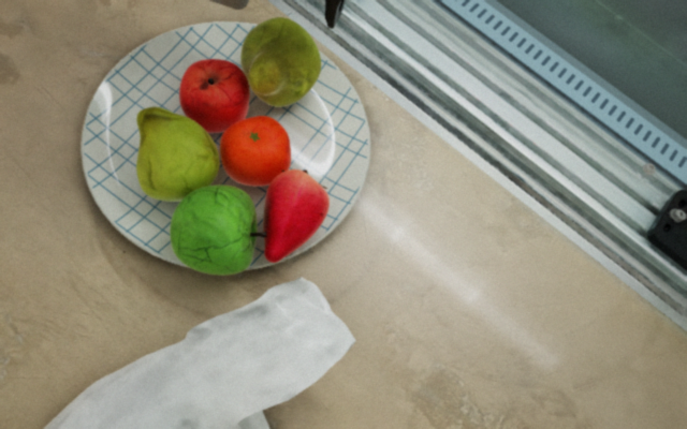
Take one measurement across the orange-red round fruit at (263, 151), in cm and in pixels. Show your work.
Physical size ≈ 5.8 cm
Endpoints: (220, 151), (290, 151)
Size in the image = 290 - 220 = 70 px
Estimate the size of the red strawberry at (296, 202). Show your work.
Physical size ≈ 6.2 cm
Endpoints: (296, 169), (296, 248)
Size in the image = 248 - 169 = 79 px
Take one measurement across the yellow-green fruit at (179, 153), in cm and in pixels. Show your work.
Physical size ≈ 6.2 cm
Endpoints: (137, 153), (218, 153)
Size in the image = 218 - 137 = 81 px
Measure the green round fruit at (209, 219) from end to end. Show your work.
Physical size ≈ 7.0 cm
Endpoints: (196, 189), (234, 273)
Size in the image = √((234 - 196)² + (273 - 189)²) = 92 px
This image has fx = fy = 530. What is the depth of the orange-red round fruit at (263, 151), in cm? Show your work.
Distance from the camera = focal length × physical size / size in the image = 530 × 5.8 / 70 = 43.9 cm
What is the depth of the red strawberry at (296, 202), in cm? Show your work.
Distance from the camera = focal length × physical size / size in the image = 530 × 6.2 / 79 = 41.6 cm
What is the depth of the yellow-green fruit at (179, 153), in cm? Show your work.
Distance from the camera = focal length × physical size / size in the image = 530 × 6.2 / 81 = 40.6 cm
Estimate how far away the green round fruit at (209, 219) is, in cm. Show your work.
Distance from the camera = focal length × physical size / size in the image = 530 × 7.0 / 92 = 40.3 cm
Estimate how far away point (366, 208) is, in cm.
48.5
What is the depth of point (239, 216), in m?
0.392
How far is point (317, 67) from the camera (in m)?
0.470
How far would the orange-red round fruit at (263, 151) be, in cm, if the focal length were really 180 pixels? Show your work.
Distance from the camera = focal length × physical size / size in the image = 180 × 5.8 / 70 = 14.9 cm
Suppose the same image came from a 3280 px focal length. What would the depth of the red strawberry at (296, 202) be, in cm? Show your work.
Distance from the camera = focal length × physical size / size in the image = 3280 × 6.2 / 79 = 257.4 cm
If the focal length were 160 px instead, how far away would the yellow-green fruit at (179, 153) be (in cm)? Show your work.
Distance from the camera = focal length × physical size / size in the image = 160 × 6.2 / 81 = 12.2 cm
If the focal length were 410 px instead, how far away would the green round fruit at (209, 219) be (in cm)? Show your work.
Distance from the camera = focal length × physical size / size in the image = 410 × 7.0 / 92 = 31.2 cm
